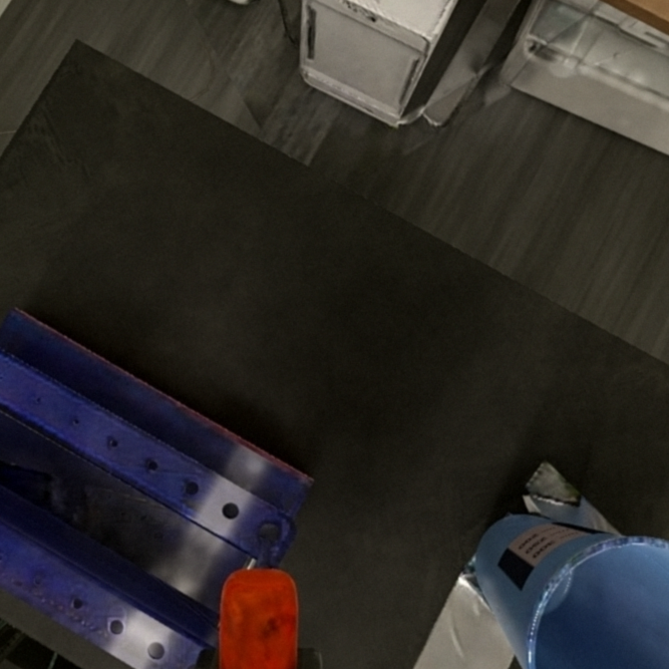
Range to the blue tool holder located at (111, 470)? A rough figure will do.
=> 13 inches
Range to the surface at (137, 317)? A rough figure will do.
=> 16 inches
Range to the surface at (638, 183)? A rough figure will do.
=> 57 inches
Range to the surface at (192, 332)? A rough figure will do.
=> 16 inches
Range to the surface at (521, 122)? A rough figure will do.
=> 57 inches
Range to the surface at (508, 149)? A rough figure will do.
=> 57 inches
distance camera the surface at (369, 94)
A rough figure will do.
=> 52 inches
